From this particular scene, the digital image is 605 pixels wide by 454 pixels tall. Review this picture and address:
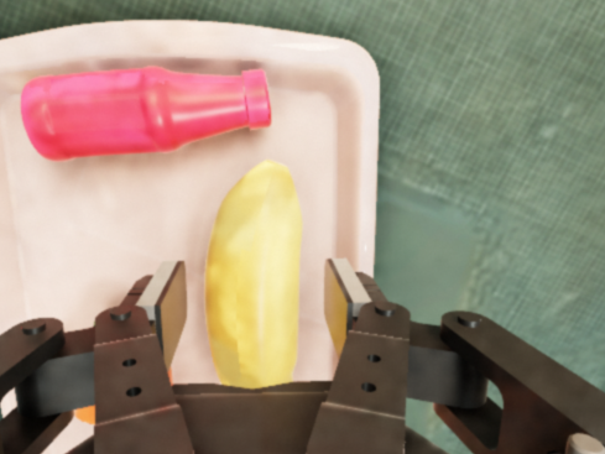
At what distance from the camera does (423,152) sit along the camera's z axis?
0.184 meters

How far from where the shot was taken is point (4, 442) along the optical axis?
9.5cm

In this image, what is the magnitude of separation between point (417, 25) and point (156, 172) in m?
0.112

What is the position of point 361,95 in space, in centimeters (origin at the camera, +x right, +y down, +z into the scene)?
(2.0, -4.6, 16.2)

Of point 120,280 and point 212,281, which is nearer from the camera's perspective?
point 212,281

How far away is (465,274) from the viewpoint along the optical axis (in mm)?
201

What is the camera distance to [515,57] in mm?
177

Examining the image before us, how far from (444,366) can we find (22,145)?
0.525ft

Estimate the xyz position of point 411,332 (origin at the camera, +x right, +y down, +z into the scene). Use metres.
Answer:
(0.026, 0.026, 0.116)

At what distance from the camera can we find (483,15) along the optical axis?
0.564 ft

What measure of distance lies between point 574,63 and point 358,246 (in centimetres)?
10.8

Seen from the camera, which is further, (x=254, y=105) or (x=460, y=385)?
(x=254, y=105)

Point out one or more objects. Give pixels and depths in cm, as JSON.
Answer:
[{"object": "yellow toy", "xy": [241, 313], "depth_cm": 15.3}]

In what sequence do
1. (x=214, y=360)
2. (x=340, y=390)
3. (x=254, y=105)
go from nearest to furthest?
(x=340, y=390), (x=254, y=105), (x=214, y=360)

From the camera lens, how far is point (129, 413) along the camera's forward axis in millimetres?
69

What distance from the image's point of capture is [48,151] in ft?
0.456

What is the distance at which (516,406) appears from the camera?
9.1 centimetres

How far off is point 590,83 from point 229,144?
14.1 cm
